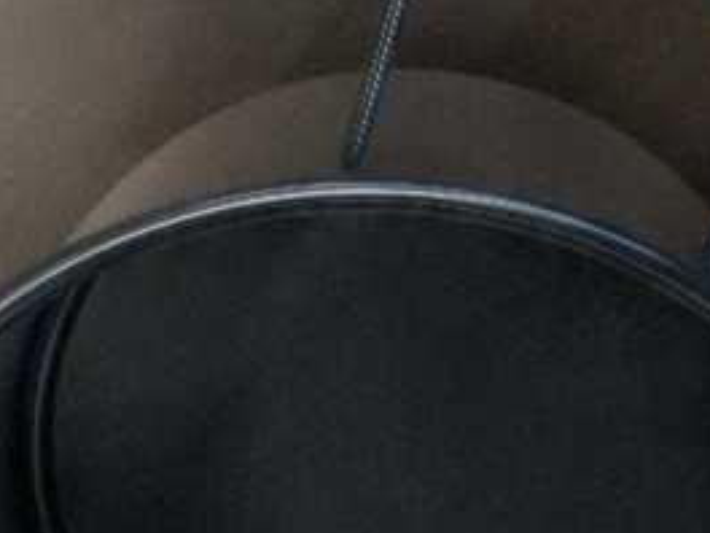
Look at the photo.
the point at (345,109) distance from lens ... 17.1cm
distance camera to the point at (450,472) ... 20.5cm
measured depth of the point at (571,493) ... 20.5cm
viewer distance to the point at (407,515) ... 20.7cm
